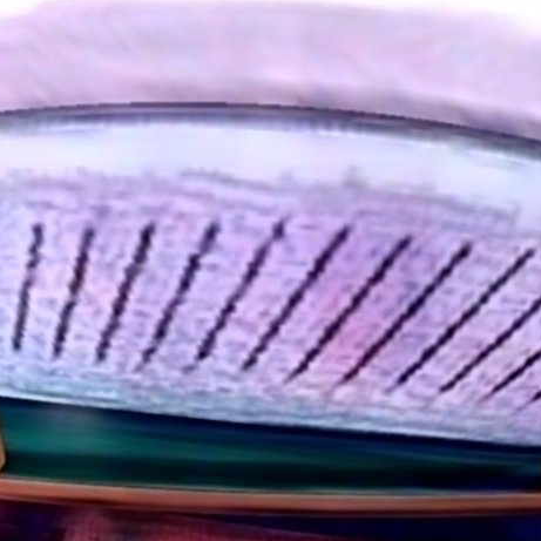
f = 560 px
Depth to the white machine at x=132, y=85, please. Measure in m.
approximately 0.107 m
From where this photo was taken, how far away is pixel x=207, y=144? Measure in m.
approximately 0.115 m
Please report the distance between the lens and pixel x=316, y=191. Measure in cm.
approximately 12.0 cm
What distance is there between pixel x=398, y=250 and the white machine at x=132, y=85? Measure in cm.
approximately 6.8 cm
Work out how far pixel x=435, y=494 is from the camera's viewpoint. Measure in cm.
approximately 15.6 cm
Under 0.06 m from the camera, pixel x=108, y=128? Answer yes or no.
no
